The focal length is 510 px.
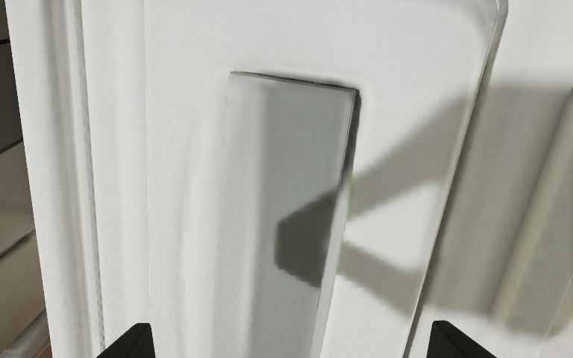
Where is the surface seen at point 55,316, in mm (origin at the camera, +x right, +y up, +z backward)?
(-76, -46, -170)

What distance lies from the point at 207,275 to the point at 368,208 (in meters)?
0.054

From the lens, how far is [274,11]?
0.385 feet

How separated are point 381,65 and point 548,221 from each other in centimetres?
5.6

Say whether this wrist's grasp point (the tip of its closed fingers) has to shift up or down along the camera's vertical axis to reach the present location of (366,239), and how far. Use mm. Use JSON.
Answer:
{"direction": "up", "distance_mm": 19}

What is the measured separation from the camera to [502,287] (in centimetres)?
14.4

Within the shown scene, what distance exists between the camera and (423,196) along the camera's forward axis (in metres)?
0.130

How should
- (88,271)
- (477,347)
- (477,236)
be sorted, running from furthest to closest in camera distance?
(88,271), (477,236), (477,347)

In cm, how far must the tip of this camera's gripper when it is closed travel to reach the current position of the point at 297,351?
4.5

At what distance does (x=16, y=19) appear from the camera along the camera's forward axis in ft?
0.417

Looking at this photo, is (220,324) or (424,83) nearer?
(424,83)

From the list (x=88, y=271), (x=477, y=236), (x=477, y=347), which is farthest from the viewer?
(x=88, y=271)

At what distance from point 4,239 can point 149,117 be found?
3.886 ft

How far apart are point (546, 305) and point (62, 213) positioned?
0.451ft

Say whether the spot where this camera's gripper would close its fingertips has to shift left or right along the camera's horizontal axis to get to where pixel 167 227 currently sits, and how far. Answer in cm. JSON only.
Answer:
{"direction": "left", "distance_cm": 3.6}

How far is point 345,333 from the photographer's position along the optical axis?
0.154 meters

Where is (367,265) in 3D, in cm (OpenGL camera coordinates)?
(2.2, -2.4, -14.2)

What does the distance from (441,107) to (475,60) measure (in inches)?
0.49

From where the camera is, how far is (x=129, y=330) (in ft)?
0.329

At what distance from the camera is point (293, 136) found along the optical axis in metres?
0.124

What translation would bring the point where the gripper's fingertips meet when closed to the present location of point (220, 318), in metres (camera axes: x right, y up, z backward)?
(-0.021, -0.006, -0.042)

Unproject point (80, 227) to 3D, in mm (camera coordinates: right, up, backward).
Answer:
(-64, -15, -158)

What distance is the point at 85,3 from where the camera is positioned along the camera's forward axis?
13.2 cm

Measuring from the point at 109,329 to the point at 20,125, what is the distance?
112.2 centimetres

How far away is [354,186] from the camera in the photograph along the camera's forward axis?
0.435 feet

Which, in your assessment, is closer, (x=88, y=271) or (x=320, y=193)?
(x=320, y=193)
